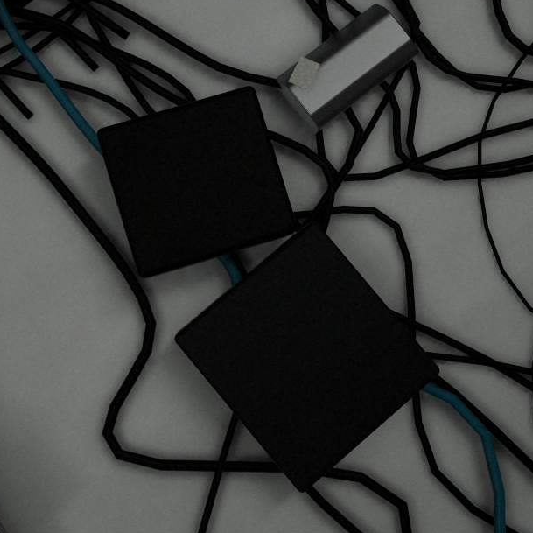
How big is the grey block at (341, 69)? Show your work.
Physical size ≈ 10.2 cm
Opposite edges: (293, 107), (399, 25)
Size in pixels = √((399 - 293)² + (107 - 25)²) = 134 px
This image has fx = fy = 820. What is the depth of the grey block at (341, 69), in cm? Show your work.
Distance from the camera = focal length × physical size / size in pixels = 820 × 10.2 / 134 = 62.4 cm
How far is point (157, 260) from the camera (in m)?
0.569
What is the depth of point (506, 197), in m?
0.644
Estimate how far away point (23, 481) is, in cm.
60.5
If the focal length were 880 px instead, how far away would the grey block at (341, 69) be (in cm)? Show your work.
Distance from the camera = focal length × physical size / size in pixels = 880 × 10.2 / 134 = 67.0 cm
